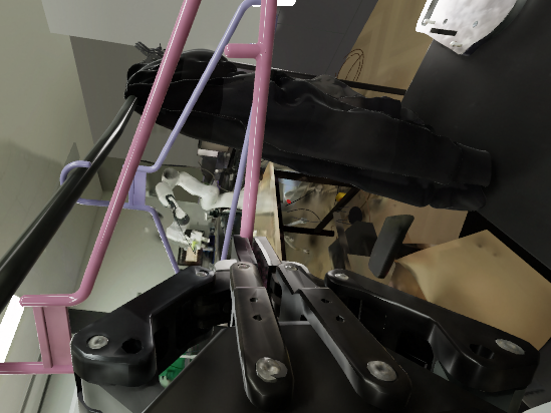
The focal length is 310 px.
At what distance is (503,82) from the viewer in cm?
77.5

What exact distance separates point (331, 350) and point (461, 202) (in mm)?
788

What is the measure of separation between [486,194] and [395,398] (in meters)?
0.791

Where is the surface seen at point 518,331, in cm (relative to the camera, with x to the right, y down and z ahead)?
(56.6, 31.9, 98.5)

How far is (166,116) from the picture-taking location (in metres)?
0.616

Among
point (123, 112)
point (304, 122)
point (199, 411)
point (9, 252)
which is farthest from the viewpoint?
point (304, 122)

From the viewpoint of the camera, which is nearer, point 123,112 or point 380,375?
point 380,375

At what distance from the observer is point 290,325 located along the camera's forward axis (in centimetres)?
9.9

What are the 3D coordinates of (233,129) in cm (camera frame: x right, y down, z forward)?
(-11.5, -17.2, 67.2)

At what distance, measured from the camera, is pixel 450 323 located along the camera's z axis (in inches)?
4.37

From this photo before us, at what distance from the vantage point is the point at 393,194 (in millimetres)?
796

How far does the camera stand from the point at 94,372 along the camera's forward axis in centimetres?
6.8

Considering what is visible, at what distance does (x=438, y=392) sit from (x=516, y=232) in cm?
72.4

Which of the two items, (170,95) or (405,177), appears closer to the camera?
(170,95)

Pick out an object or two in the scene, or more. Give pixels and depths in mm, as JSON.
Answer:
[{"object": "metal plate", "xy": [486, 5], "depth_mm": 808}, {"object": "black garment", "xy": [320, 144], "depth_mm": 679}, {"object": "purple hanger", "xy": [138, 203], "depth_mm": 322}, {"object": "pink hanger", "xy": [50, 340], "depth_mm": 148}]

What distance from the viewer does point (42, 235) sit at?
207 mm

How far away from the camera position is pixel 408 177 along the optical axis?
79.7 cm

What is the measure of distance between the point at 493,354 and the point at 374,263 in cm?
117.9
